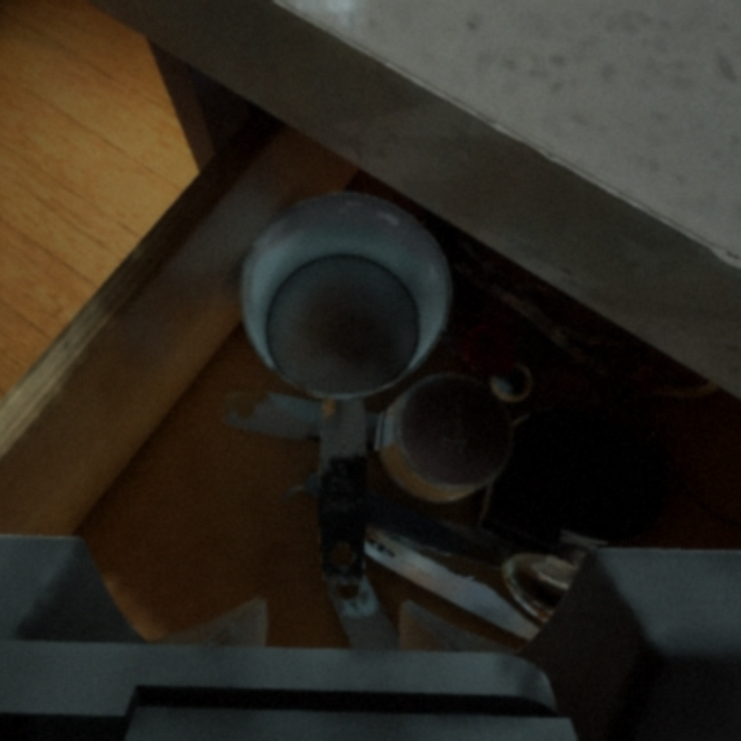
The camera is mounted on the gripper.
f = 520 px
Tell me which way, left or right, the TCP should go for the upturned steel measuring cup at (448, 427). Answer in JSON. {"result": "right"}
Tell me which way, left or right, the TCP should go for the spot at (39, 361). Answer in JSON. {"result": "left"}
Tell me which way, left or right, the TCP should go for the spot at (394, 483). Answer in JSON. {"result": "right"}
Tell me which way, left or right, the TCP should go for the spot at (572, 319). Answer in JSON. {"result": "right"}
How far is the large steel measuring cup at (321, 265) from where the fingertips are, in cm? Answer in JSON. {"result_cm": 16.2}
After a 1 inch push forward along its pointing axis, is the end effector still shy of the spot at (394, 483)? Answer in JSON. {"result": true}
